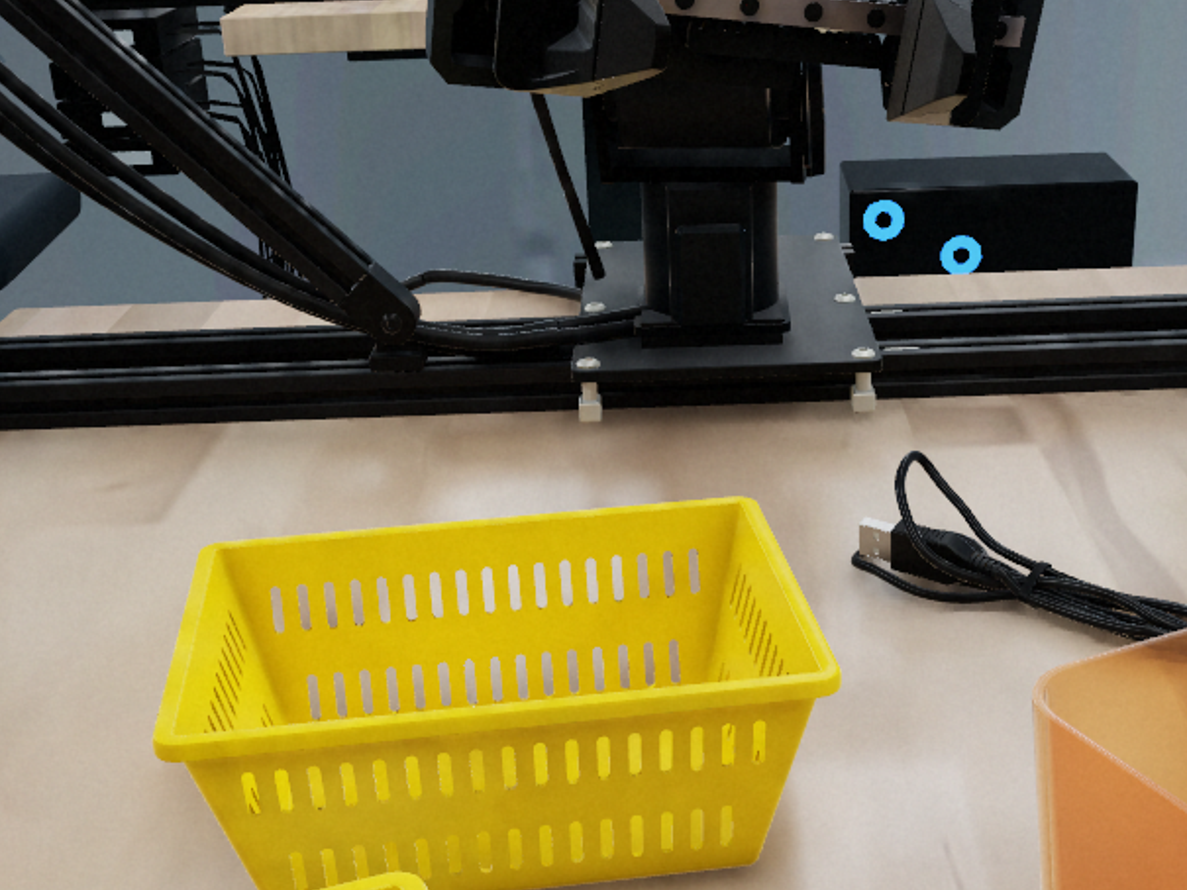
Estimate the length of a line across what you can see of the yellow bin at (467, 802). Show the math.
Physical size ≈ 15.1 cm
Edges: (153, 736), (841, 675)
Apparent size = √((841 − 153)² + (736 − 675)²) = 691 px
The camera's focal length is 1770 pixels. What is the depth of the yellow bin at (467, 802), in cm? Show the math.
Distance = focal length × physical size ÷ apparent size = 1770 × 15.1 ÷ 691 = 38.7 cm
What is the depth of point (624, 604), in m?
0.493
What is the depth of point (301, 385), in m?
0.738
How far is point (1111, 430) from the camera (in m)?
0.697
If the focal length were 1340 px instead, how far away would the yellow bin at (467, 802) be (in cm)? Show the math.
Distance = focal length × physical size ÷ apparent size = 1340 × 15.1 ÷ 691 = 29.3 cm
